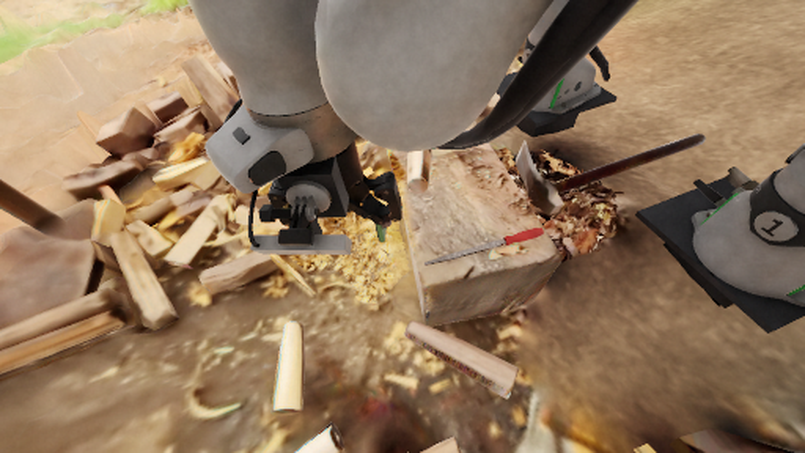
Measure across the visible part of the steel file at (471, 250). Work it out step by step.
Physical size ~ 19.7 cm
Edge pixels: (424, 264), (543, 230)
Size in the image = sqrt((543 - 424)**2 + (264 - 230)**2) = 124 px
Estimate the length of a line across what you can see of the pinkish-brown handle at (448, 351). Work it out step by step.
Physical size ~ 19.6 cm
Edge pixels: (405, 330), (514, 384)
Size in the image = sqrt((514 - 405)**2 + (384 - 330)**2) = 122 px
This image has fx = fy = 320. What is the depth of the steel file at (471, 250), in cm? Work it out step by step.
Depth = focal length * physical size / size in the image = 320 * 19.7 / 124 = 50.8 cm
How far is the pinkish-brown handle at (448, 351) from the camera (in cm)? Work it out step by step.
Depth = focal length * physical size / size in the image = 320 * 19.6 / 122 = 51.4 cm
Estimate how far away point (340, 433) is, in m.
0.515
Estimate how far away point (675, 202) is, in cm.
58.8
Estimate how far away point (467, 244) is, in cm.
52.2
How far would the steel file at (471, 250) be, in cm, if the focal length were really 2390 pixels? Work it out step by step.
Depth = focal length * physical size / size in the image = 2390 * 19.7 / 124 = 379.7 cm
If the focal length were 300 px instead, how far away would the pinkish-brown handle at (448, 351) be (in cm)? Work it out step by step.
Depth = focal length * physical size / size in the image = 300 * 19.6 / 122 = 48.2 cm
